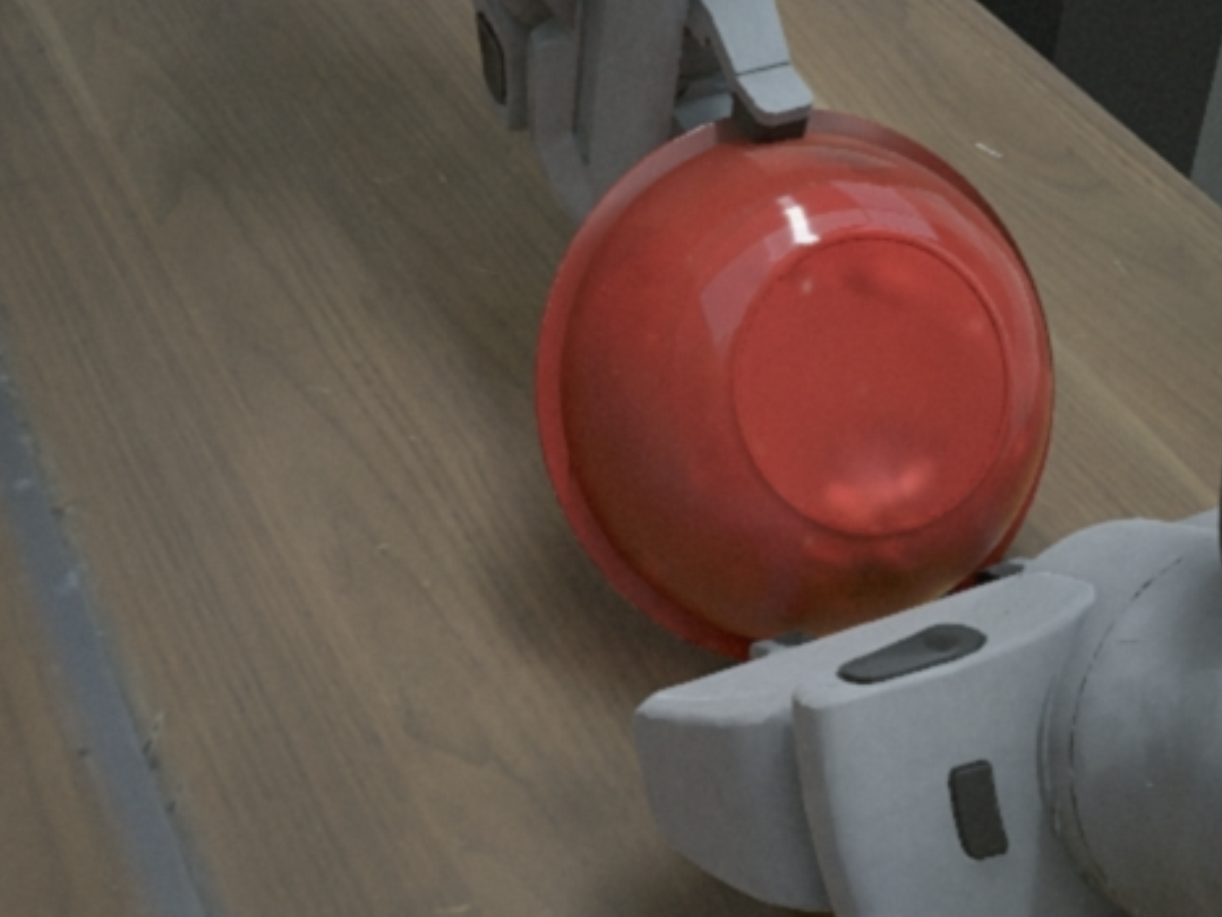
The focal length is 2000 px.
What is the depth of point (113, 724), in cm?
57.9
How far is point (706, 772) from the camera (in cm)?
46.6
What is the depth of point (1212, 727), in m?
0.37
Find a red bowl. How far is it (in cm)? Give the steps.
Location: (860, 442)
Edge pixels: (543, 454), (1037, 290)
Apparent size = √((1037 - 543)² + (454 - 290)²) = 521 px
Physical size ≈ 15.0 cm
Depth = focal length × physical size / apparent size = 2000 × 15.0 / 521 = 57.6 cm
